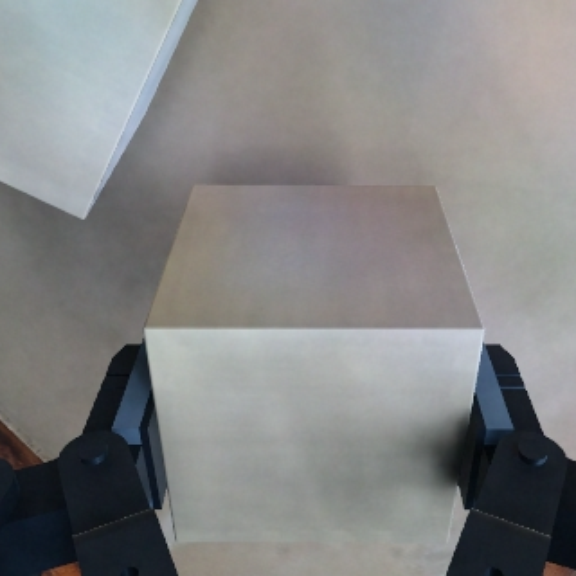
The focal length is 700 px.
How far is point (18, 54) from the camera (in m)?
0.126
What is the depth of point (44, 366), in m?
0.251
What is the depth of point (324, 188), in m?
0.171
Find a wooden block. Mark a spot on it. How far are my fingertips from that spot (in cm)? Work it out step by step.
Where the fingertips would meet: at (313, 357), depth ≈ 16.4 cm
Wooden block: at (364, 366), depth ≈ 12.7 cm
Ahead = object depth − fingertip depth = 12.7 − 16.4 = -3.7 cm
Right of the fingertips ≈ 0.9 cm
Down from the fingertips ≈ -0.2 cm
Total distance = √(ahead² + right² + down²) = √((-3.7)² + 0.9² + (-0.2)²) = 3.8 cm
